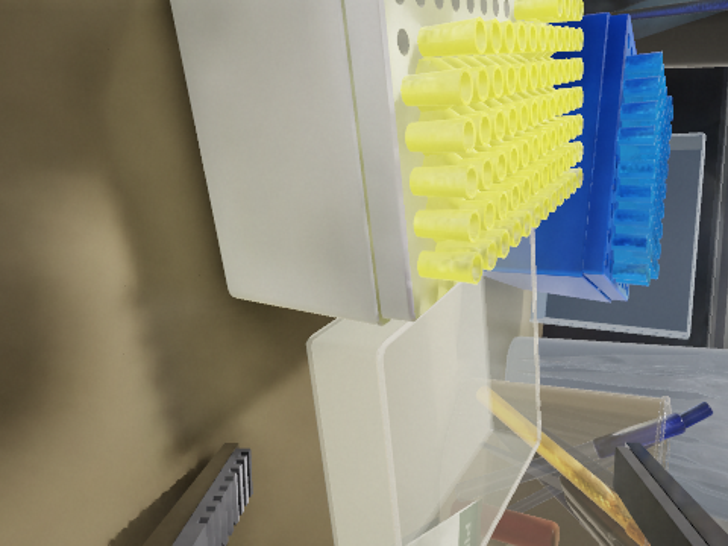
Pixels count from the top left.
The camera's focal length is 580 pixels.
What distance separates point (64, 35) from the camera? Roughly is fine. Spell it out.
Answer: eleven centimetres
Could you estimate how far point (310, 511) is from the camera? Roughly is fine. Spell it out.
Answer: nineteen centimetres
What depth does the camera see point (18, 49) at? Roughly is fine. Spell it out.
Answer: eleven centimetres
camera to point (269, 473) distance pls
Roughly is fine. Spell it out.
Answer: seventeen centimetres
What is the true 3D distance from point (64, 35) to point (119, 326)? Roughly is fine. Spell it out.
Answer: six centimetres
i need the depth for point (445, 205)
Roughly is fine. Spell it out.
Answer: thirteen centimetres
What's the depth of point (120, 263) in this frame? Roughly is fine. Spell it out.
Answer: thirteen centimetres
